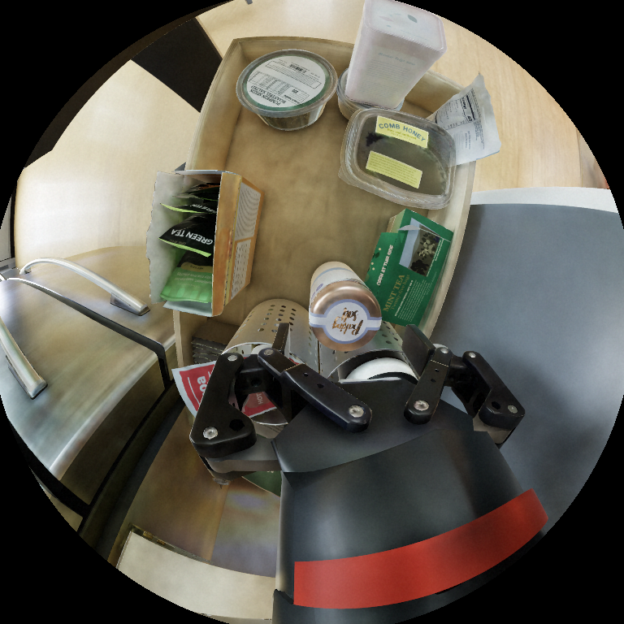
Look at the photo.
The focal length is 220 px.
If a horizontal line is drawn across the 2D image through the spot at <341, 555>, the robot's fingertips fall above it.
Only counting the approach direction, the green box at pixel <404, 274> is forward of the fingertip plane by 71 mm.
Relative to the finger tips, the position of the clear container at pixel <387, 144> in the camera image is higher.
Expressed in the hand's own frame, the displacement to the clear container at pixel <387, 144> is 60 mm to the right, 180 mm up and 99 mm forward.
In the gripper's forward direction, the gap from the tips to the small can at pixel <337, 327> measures 19 mm.
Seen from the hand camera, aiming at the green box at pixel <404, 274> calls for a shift up.
